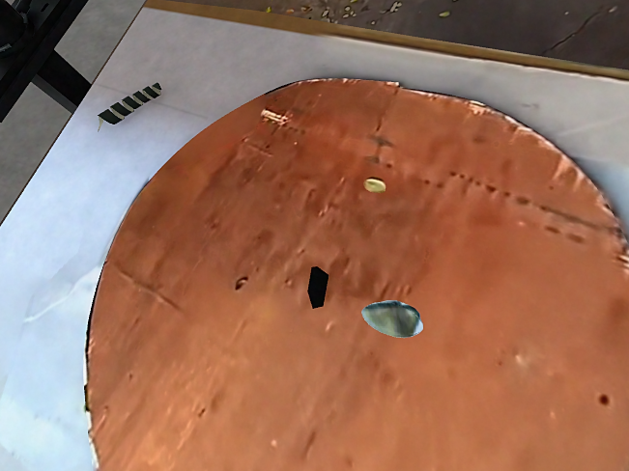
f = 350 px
Question: Depth comparison between the black spiral at (156, 92) and the fallen leaf at (401, 325): which is farther? Reply in plain English.
Answer: Of the black spiral at (156, 92) and the fallen leaf at (401, 325), the one sitting further away is the black spiral.

Question: distance from camera to the spot at (111, 370)? Reply in plain English.
Answer: The spot at (111, 370) sits 31.7 cm from the camera.

Question: How far is the black spiral at (156, 92) from the spot at (272, 148)? Reply in plain English.
Answer: The distance from the black spiral at (156, 92) to the spot at (272, 148) is 17.5 cm.

Question: Please report the distance between the lens and the spot at (272, 148). Reply in plain English.
Answer: The spot at (272, 148) is at a depth of 36.2 cm.

Question: Which has the larger depth value, the round copper-orange disk at (560, 392) or the spot at (143, 306)? Reply in plain English.
Answer: Between the spot at (143, 306) and the round copper-orange disk at (560, 392), the one that lies farther from the camera is the spot at (143, 306).

Question: distance from camera to the spot at (439, 239)? Reply in plain English.
Answer: Relative to the camera, the spot at (439, 239) sits at a depth of 29.9 cm.

Question: In this picture, how far from the camera is the spot at (399, 323)? Reply in plain English.
Answer: The camera is separated from the spot at (399, 323) by 28.2 cm.

